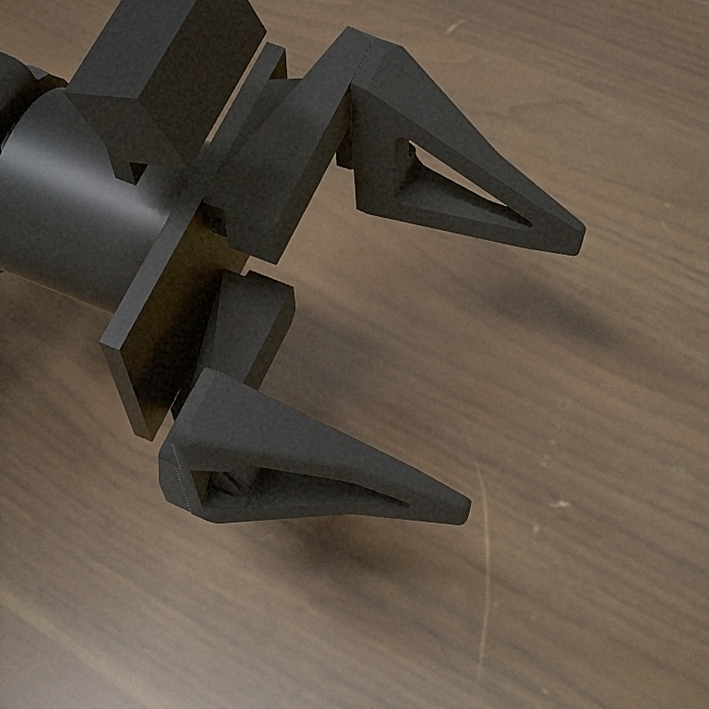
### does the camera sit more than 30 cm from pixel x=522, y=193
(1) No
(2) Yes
(2) Yes

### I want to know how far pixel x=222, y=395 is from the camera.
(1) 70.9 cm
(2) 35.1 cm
(2) 35.1 cm

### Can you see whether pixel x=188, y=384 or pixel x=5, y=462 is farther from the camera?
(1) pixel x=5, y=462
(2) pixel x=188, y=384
(1) pixel x=5, y=462

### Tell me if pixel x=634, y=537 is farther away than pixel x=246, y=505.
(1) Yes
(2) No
(1) Yes

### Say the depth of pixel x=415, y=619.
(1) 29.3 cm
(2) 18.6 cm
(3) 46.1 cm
(3) 46.1 cm

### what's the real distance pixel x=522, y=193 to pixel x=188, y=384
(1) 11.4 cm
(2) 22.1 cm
(1) 11.4 cm

